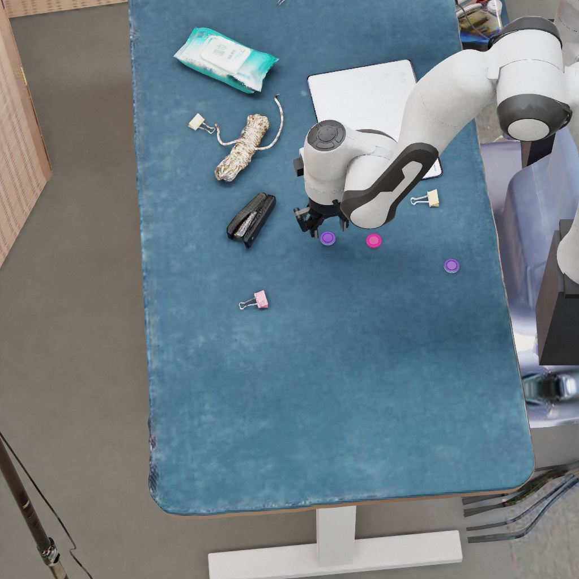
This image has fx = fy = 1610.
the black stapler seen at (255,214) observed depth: 3.2 metres
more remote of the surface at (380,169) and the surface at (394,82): The surface at (394,82)
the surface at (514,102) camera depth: 2.6 metres
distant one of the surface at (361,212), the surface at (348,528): The surface at (348,528)
